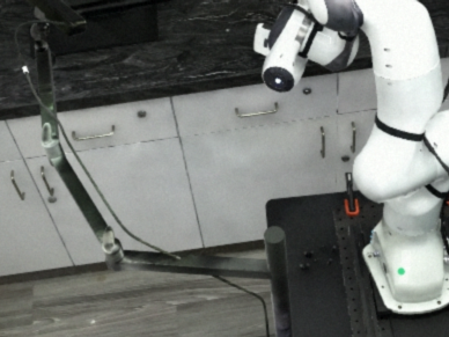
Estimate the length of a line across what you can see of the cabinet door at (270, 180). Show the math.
True size ≈ 41.5 cm
Edge pixels: (192, 192), (336, 171)
Size in pixels = √((336 − 192)² + (192 − 171)²) = 146 px
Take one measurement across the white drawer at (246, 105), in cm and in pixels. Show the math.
True size ≈ 40.9 cm
Edge pixels: (176, 116), (336, 93)
Size in pixels = √((336 − 176)² + (116 − 93)²) = 162 px
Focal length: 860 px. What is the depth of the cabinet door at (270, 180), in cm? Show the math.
Depth = focal length × true size ÷ size in pixels = 860 × 41.5 ÷ 146 = 244.5 cm
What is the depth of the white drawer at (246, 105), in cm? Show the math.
Depth = focal length × true size ÷ size in pixels = 860 × 40.9 ÷ 162 = 217.1 cm
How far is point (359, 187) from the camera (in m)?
1.526
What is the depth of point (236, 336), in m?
2.615
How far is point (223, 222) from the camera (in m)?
2.578
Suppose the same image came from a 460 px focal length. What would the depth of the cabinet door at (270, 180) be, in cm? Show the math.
Depth = focal length × true size ÷ size in pixels = 460 × 41.5 ÷ 146 = 130.8 cm
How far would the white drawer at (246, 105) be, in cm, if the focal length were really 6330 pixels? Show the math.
Depth = focal length × true size ÷ size in pixels = 6330 × 40.9 ÷ 162 = 1598.1 cm
